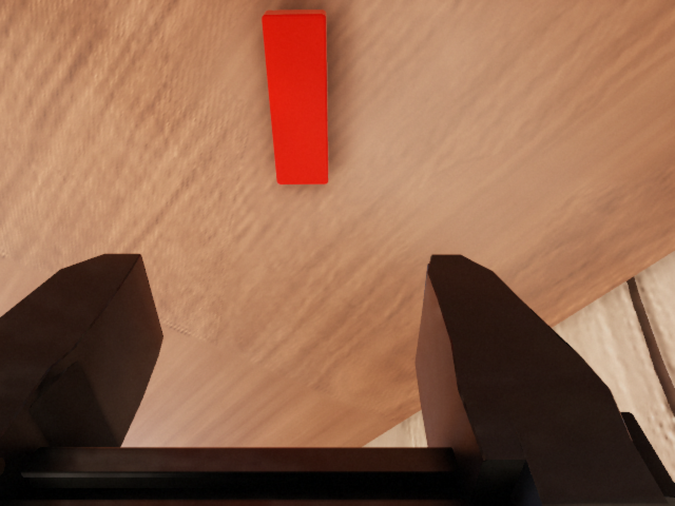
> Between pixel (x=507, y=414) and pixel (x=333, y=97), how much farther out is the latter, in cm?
About 8.9 centimetres
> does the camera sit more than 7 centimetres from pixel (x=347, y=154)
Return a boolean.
True
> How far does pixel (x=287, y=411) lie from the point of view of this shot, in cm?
About 23.2 centimetres
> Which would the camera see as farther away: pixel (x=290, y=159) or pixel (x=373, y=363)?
Pixel (x=373, y=363)
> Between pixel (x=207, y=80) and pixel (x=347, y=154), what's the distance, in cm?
About 4.8 centimetres
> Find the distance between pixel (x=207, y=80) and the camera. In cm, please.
About 13.8 centimetres
